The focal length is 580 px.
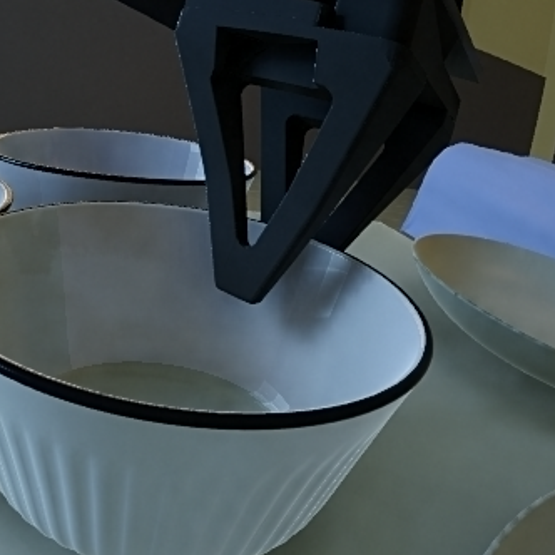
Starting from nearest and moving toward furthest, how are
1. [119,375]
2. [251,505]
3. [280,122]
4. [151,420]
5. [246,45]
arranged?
[151,420]
[251,505]
[246,45]
[119,375]
[280,122]

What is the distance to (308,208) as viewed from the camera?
5.80 inches

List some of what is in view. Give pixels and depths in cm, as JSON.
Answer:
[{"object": "white bowl", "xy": [173, 415], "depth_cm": 7.6}]

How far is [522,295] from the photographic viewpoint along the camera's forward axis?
0.362 metres

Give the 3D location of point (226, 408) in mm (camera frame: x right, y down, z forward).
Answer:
(-15, 40, 173)

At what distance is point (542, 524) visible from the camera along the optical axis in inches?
4.71

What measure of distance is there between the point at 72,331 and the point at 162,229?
42 mm

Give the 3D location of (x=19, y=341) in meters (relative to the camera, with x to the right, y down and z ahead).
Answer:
(-0.070, 0.017, 0.147)

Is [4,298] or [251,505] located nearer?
[251,505]

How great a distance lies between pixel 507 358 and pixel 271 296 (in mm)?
128

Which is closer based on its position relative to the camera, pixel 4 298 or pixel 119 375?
pixel 4 298

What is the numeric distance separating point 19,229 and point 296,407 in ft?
0.305

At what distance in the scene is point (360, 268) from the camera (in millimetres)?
159

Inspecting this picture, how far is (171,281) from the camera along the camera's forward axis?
0.179 meters

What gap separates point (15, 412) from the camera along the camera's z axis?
82mm

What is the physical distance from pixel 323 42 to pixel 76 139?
187 mm

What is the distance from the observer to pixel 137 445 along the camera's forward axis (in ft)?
0.261

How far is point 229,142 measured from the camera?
0.157 metres
